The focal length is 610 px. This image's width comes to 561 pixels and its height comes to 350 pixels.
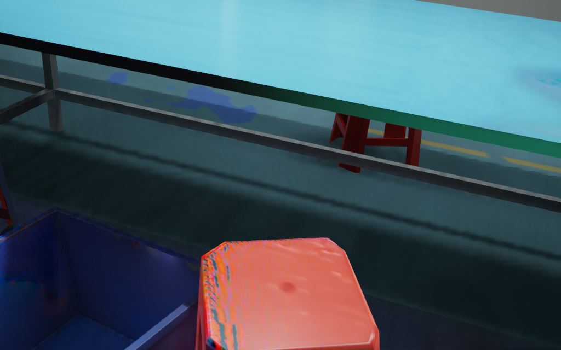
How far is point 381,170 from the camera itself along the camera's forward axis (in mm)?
2183

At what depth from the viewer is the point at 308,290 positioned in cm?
102.2

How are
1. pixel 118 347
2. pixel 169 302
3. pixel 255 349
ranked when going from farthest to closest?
pixel 118 347 > pixel 169 302 > pixel 255 349

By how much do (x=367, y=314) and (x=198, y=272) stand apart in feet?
1.640

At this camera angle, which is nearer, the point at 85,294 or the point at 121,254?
the point at 121,254

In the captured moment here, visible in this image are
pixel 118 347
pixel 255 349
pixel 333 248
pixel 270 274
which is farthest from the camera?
pixel 118 347

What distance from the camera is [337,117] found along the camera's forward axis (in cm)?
264.1

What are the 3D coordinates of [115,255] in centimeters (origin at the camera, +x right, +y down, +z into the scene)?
(-40.1, 19.6, 148.2)

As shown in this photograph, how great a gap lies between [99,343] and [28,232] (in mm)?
342

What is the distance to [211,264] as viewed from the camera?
1.055m

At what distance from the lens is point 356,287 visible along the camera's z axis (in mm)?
1041

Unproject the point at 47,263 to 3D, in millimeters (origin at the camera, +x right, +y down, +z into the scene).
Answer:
(-581, 222, 1525)

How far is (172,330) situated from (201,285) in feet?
0.793

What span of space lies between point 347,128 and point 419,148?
1.068 ft

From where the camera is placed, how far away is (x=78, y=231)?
151.3 cm

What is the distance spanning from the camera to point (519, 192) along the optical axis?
204.8 centimetres

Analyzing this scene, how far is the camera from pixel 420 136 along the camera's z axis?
2.520 metres

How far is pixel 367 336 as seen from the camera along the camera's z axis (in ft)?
3.102

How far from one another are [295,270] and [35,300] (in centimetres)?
78.6

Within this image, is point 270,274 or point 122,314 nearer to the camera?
point 270,274

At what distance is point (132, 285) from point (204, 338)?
0.574m

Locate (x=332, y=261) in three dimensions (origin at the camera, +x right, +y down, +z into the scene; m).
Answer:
(0.093, 0.155, 1.093)

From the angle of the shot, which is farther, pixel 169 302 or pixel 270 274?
pixel 169 302
